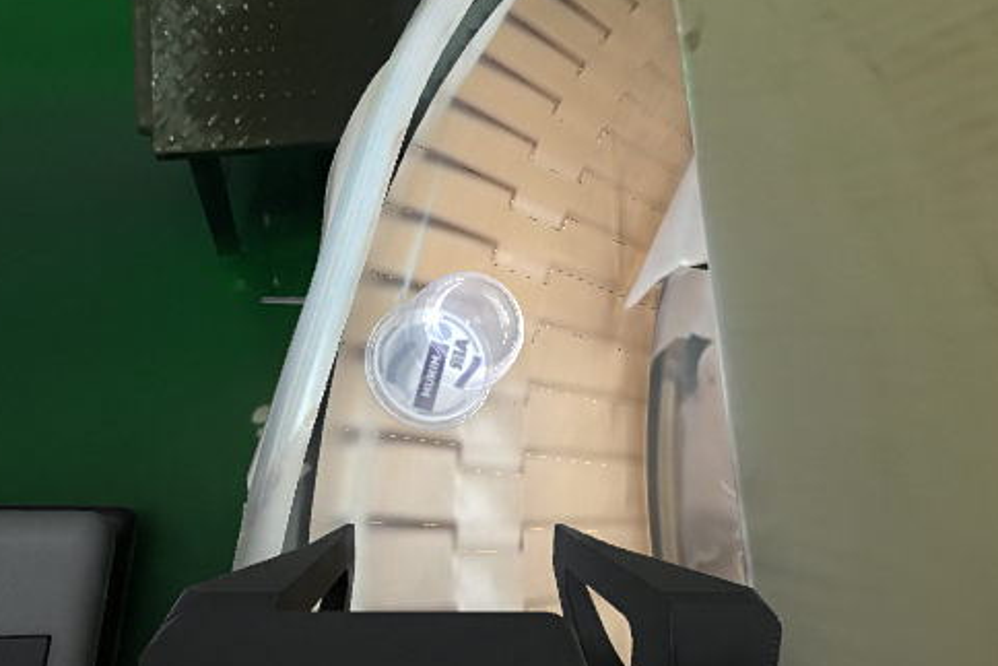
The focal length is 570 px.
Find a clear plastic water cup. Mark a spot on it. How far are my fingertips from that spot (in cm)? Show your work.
Where the fingertips would meet: at (454, 544), depth ~ 17.6 cm
Clear plastic water cup: at (454, 357), depth ~ 21.8 cm
Ahead = object depth - fingertip depth = 21.8 - 17.6 = 4.2 cm
Right of the fingertips ~ 0.2 cm
Down from the fingertips ~ -5.4 cm
Total distance = sqrt(ahead**2 + right**2 + down**2) = sqrt(4.2**2 + 0.2**2 + (-5.4)**2) = 6.8 cm
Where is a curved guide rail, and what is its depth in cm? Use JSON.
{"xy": [353, 213], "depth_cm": 24.8}
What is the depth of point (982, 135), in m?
0.127
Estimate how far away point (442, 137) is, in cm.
33.9
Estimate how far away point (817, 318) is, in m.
0.140
